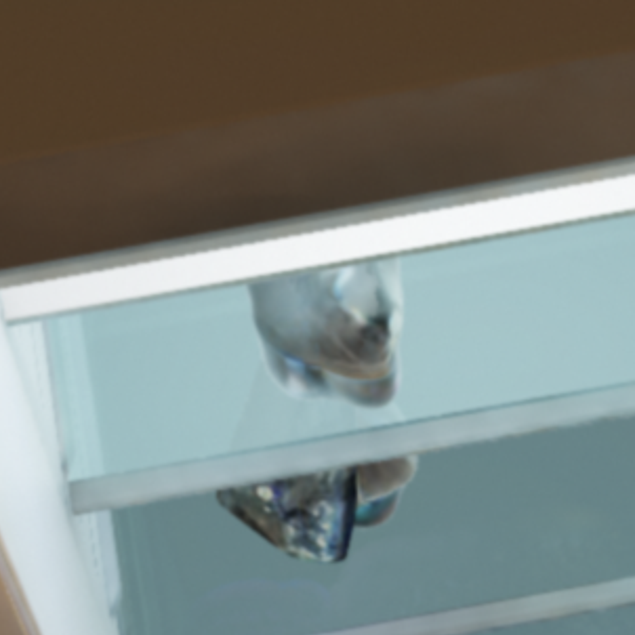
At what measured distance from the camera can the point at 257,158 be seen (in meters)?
0.670

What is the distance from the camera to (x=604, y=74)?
2.182 ft

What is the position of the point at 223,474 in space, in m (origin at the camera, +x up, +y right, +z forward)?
(-0.078, -0.047, 1.186)

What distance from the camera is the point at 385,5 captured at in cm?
66.8

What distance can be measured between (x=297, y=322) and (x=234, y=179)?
438 mm

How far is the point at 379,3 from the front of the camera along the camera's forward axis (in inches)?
26.30

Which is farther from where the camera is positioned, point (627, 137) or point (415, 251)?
point (415, 251)

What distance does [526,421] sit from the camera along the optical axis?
3.913 feet

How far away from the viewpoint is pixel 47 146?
0.651 meters

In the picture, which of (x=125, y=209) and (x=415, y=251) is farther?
(x=415, y=251)

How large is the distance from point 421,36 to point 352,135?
3.3cm

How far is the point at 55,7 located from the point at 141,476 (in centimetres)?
54.2

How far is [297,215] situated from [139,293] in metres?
0.305

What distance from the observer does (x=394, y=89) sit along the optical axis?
0.655 metres

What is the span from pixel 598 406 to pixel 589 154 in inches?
19.89

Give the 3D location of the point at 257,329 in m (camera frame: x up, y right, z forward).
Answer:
(-0.005, -0.028, 1.131)

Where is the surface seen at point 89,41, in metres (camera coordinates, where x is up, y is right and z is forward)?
(0.077, -0.064, 0.666)

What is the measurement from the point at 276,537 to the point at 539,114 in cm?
69.4

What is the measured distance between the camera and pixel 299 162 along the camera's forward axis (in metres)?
0.676

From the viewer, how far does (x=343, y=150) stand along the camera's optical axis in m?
0.675
